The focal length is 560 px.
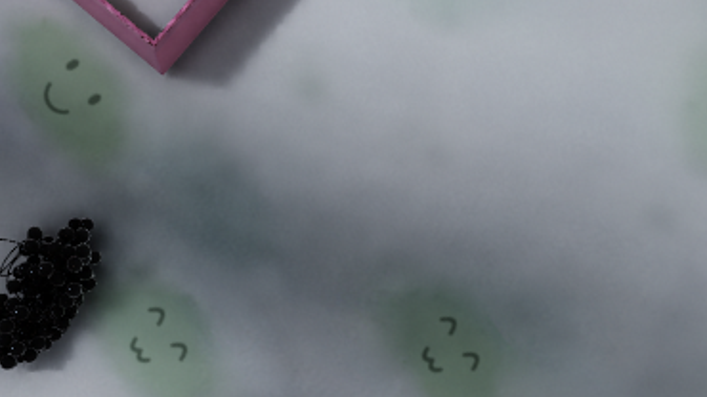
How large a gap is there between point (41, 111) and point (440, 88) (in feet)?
0.569

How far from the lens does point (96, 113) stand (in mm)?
235

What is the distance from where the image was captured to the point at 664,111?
10.57 inches

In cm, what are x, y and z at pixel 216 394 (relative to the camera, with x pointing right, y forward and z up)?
(-5.9, 23.0, -8.4)

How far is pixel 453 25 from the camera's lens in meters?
0.260

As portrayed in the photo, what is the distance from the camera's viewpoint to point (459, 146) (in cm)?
25.5

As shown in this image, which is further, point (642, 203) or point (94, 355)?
point (642, 203)

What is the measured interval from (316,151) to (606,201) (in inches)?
5.01

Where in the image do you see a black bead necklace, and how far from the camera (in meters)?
[31, 271], 0.206 meters

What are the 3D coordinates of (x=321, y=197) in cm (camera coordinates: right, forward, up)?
(-1.5, 24.5, 0.0)

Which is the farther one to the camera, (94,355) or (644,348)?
(644,348)

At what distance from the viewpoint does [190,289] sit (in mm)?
233

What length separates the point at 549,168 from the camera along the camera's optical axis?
10.21 inches

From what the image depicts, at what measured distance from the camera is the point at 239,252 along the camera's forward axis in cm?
23.7

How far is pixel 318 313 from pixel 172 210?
0.077 meters

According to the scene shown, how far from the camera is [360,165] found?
24.8 cm

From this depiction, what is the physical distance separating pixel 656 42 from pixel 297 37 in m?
0.156
